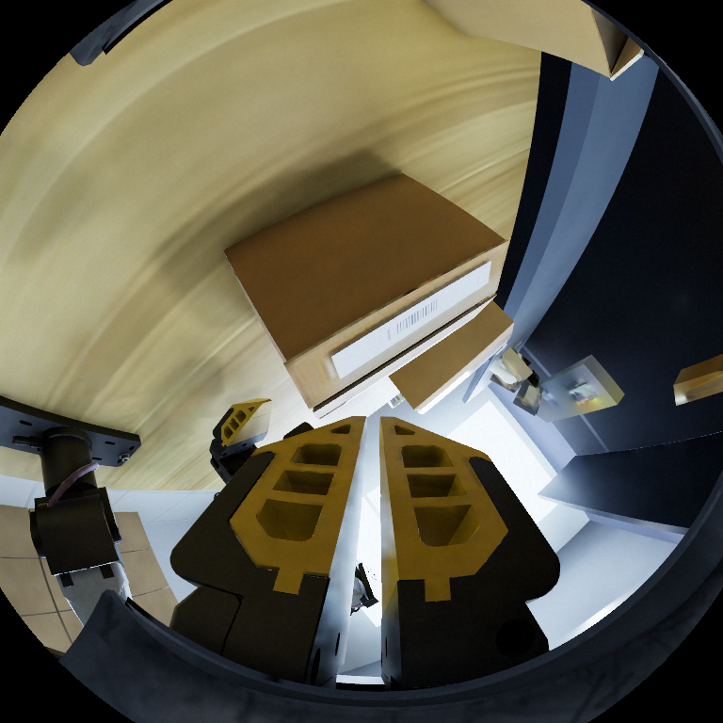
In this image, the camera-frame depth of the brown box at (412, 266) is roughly 174 mm.
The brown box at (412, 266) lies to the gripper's right.
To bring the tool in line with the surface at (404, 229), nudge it right.
